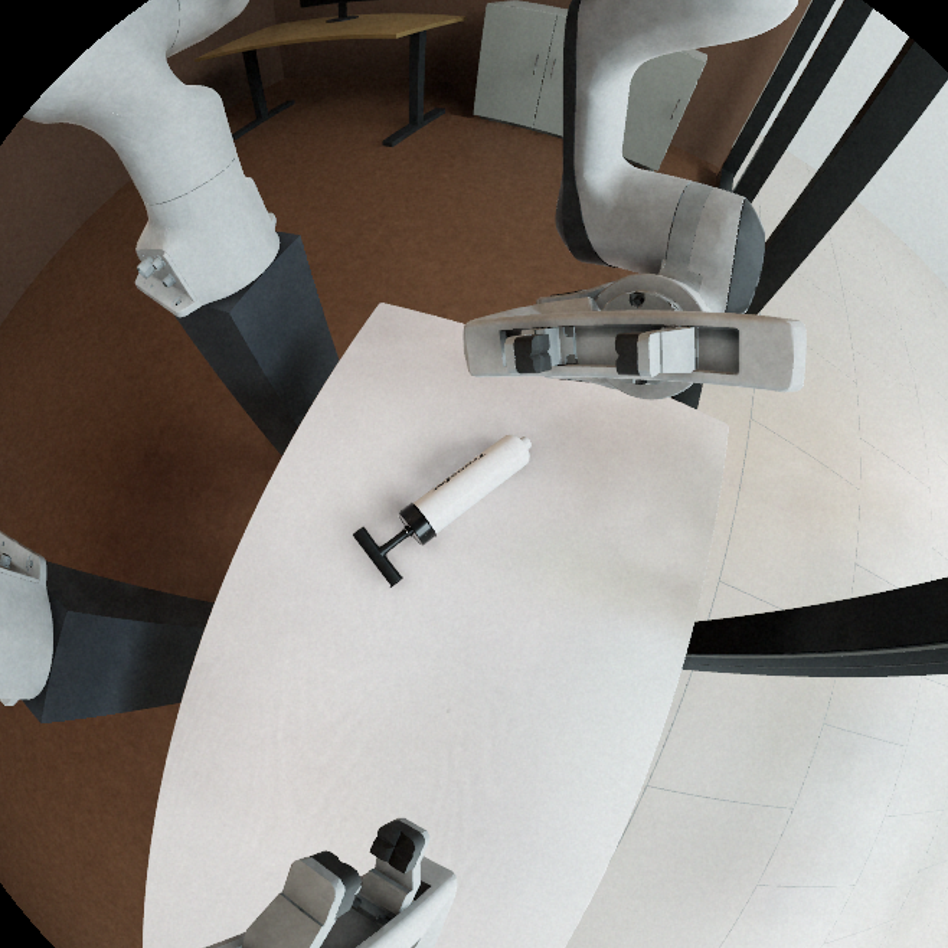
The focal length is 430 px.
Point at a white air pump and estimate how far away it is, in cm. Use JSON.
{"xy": [434, 510], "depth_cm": 37.0}
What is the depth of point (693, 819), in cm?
101.7
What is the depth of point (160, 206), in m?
0.243
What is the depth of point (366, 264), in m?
1.429
